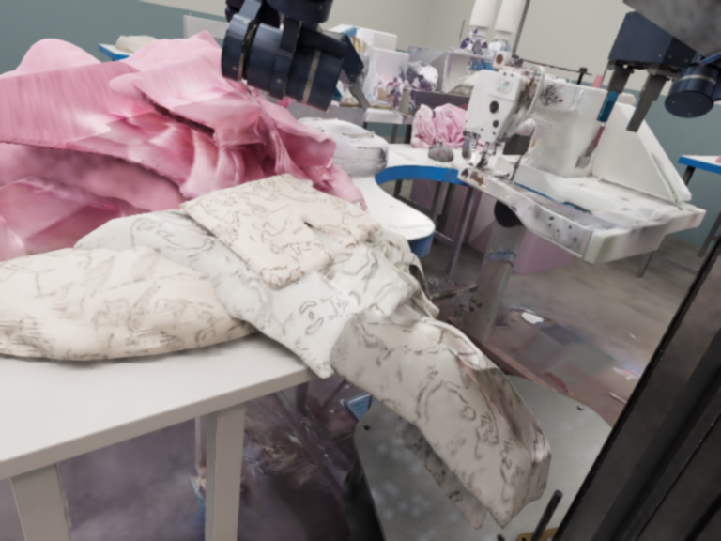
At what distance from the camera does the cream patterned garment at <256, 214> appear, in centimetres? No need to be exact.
52
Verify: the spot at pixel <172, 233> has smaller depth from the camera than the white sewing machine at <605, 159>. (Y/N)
Y
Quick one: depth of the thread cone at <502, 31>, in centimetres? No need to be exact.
123
